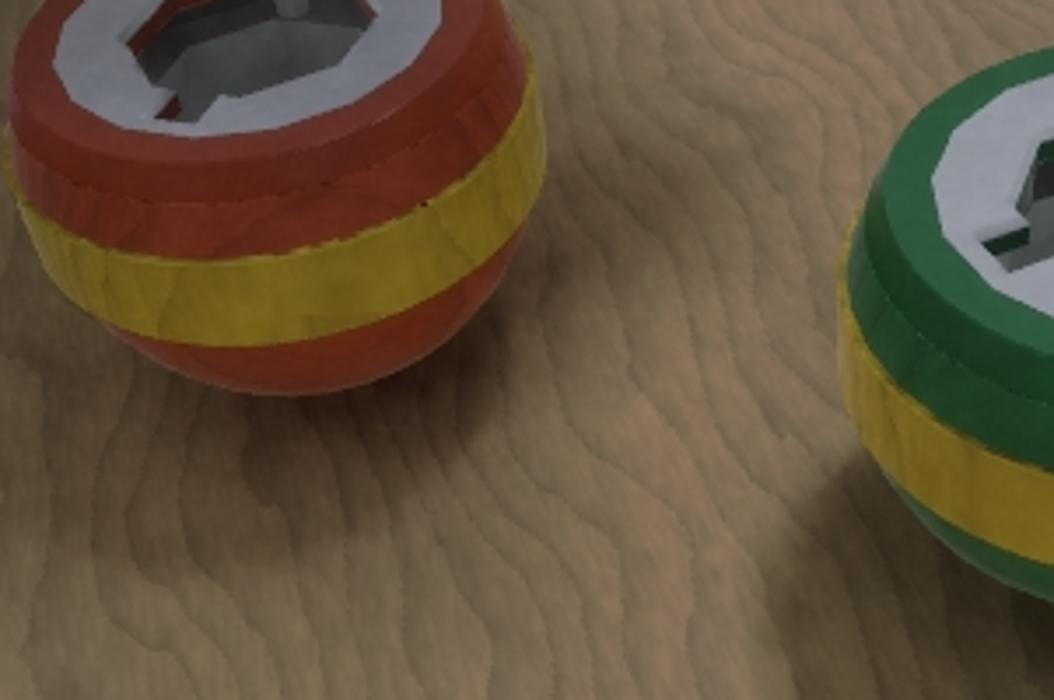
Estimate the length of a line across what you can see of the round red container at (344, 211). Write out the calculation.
Actual span ≈ 6.2 cm
Opposite edges: (4, 150), (545, 150)
Span in the image = 545 - 4 = 541 px
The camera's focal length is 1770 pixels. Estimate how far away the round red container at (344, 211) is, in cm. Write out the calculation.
Distance from the camera = focal length * actual span / span in the image = 1770 * 6.2 / 541 = 20.3 cm
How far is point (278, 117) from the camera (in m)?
0.19
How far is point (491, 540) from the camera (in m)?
0.21
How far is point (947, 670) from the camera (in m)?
0.20
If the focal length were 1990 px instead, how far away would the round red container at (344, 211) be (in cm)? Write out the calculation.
Distance from the camera = focal length * actual span / span in the image = 1990 * 6.2 / 541 = 22.8 cm
